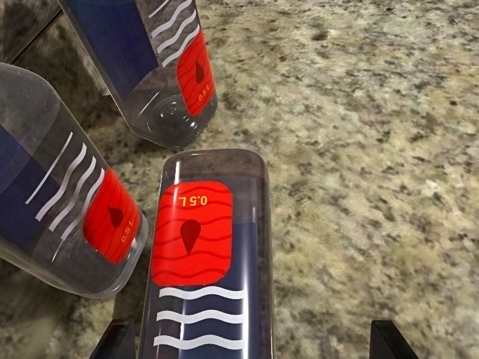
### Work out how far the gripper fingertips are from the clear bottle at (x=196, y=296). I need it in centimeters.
About 2.8 centimeters straight-line.

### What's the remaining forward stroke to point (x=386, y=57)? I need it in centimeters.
Point (x=386, y=57): 17.8 centimeters.

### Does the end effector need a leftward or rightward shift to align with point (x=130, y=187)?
Pretty sure it's left.

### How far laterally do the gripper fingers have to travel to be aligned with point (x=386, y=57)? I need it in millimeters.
Probably 115 millimeters right.

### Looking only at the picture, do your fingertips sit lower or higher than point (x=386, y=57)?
The fingertips are lower in the picture.

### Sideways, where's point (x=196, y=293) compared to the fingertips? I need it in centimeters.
Estimate: 2.3 centimeters left.

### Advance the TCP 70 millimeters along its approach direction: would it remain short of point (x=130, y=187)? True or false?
true

